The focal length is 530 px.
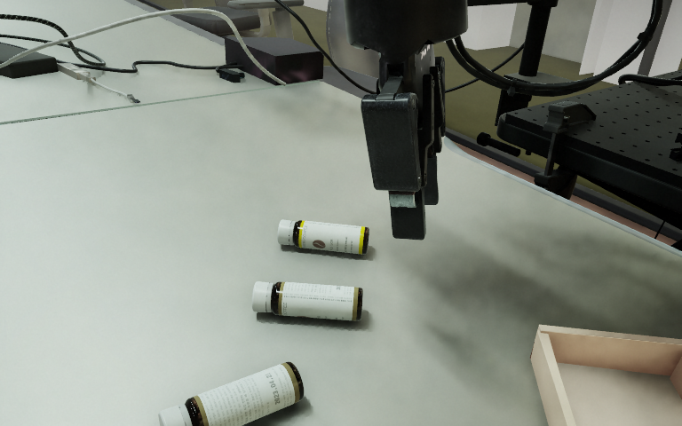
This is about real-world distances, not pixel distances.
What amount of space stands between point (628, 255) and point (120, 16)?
55.86 inches

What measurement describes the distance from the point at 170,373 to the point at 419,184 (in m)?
0.194

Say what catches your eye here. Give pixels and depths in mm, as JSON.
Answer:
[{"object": "white bottle", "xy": [308, 234], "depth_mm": 455}, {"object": "cable", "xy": [75, 37], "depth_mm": 738}]

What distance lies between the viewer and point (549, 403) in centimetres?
31.3

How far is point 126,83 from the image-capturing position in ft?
2.920

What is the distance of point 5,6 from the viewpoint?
150.8 centimetres

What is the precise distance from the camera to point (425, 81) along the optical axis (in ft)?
1.062

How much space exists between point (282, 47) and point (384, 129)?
2.379ft

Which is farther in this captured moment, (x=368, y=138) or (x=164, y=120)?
(x=164, y=120)

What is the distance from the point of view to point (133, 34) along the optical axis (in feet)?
4.110

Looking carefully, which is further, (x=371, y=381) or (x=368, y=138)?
(x=371, y=381)

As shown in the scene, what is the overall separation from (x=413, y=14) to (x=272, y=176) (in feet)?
1.093

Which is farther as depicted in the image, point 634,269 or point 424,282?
point 634,269

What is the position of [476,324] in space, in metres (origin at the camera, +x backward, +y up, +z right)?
(-0.390, -0.081, 0.099)

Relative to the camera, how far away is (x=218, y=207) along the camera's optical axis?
0.528 metres

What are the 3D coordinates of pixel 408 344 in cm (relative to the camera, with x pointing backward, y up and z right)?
(-36.7, -9.1, 4.6)

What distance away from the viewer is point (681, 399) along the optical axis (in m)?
0.333

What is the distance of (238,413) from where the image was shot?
0.289 metres
